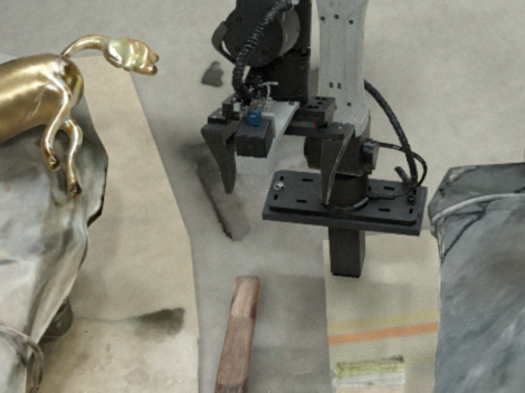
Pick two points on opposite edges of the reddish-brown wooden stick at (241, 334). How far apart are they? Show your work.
Actual size ≈ 3.7 cm
Edge pixels: (225, 332), (253, 336)
Apparent size = √((253 - 225)² + (336 - 332)²) = 28 px
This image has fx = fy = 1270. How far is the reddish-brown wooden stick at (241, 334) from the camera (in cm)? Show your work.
Depth = focal length · actual size / apparent size = 1270 · 3.7 / 28 = 167.8 cm
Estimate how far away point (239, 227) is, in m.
1.841
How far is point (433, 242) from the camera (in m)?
1.805
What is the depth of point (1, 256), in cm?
147.0
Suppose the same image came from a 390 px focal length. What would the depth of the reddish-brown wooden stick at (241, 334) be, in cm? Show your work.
Depth = focal length · actual size / apparent size = 390 · 3.7 / 28 = 51.5 cm
